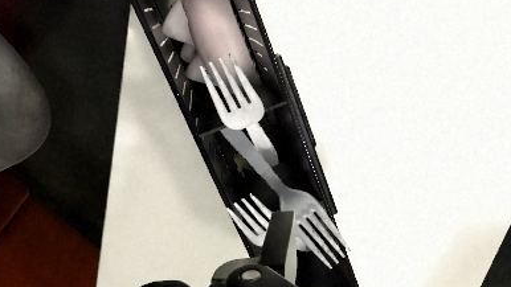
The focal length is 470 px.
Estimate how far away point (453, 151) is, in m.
0.464
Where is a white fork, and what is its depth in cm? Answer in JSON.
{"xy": [248, 118], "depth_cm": 27.9}
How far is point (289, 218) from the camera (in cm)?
14.6
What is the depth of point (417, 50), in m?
0.419
